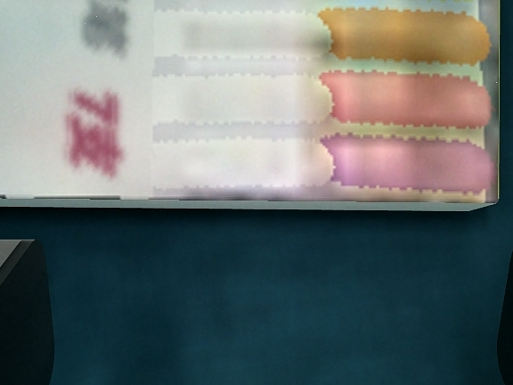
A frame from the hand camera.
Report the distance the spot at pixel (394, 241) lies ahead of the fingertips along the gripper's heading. 5.1 cm
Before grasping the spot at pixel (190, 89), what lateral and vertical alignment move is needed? 1.4 cm left, 2.1 cm up
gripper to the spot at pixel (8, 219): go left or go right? left
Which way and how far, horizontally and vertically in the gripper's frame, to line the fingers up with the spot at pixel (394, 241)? 3.0 cm right, 1.3 cm down
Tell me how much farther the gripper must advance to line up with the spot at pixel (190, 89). 4.8 cm
